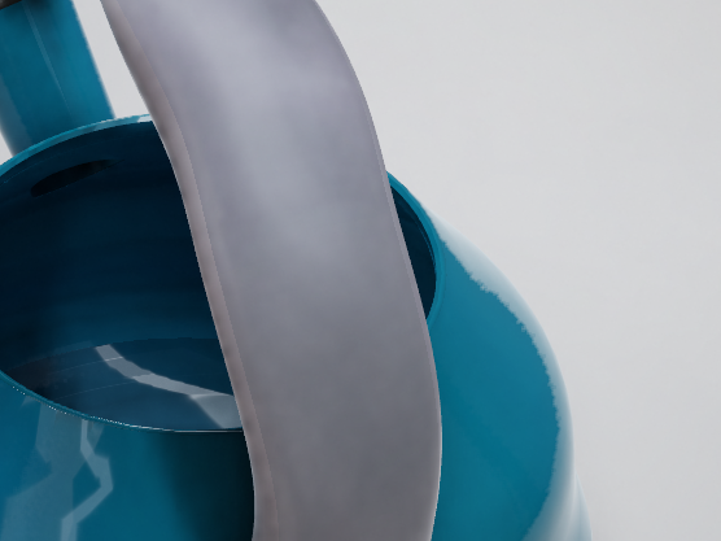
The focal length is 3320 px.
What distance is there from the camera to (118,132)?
20.17 inches

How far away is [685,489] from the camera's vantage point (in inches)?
22.02

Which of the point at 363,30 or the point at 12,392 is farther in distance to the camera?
the point at 363,30

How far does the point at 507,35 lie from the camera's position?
0.66 meters

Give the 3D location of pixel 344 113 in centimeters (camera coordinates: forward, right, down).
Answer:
(43.4, -0.2, -2.0)

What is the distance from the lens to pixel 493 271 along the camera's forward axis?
20.09 inches

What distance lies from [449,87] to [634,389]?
3.63 inches

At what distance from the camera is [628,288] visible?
600 millimetres

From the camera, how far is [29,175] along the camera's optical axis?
519mm

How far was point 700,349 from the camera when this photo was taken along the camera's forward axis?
0.59m

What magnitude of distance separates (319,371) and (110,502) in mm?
47

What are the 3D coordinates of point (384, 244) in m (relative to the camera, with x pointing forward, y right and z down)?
(0.429, 0.003, -0.003)

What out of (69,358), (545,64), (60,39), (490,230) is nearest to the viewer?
(60,39)

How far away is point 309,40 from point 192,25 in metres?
0.01

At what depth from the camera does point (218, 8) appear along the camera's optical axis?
0.44 metres

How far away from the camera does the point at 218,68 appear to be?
43.3 centimetres

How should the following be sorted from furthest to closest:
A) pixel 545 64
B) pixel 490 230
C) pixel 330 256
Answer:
pixel 545 64 > pixel 490 230 > pixel 330 256

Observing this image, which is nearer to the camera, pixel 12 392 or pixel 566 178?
pixel 12 392

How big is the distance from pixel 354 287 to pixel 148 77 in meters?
0.04

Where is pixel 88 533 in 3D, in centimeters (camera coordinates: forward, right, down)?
(45.8, -3.7, 3.6)

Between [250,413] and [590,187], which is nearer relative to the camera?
[250,413]

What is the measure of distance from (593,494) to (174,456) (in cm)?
12.0
